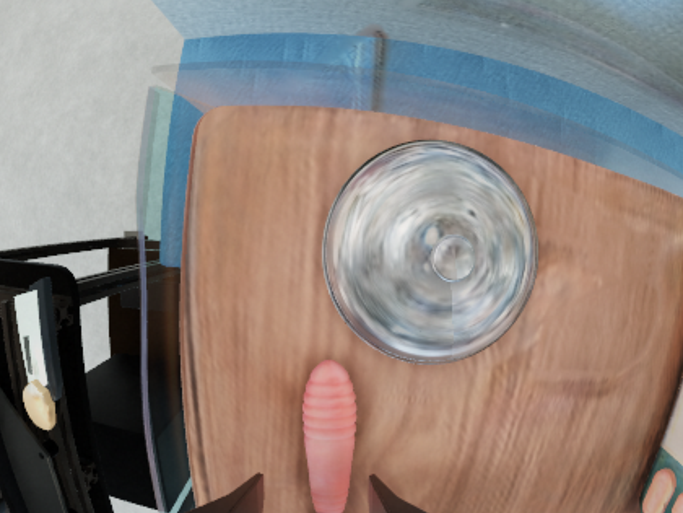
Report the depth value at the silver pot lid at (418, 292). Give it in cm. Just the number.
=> 13.2
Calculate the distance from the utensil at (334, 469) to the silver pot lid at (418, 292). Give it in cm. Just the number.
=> 8.4
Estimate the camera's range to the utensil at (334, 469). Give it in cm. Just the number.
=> 13.7
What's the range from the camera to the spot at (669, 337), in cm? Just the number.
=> 14.8
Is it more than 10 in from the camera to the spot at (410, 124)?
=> no
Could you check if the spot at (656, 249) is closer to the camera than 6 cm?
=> no
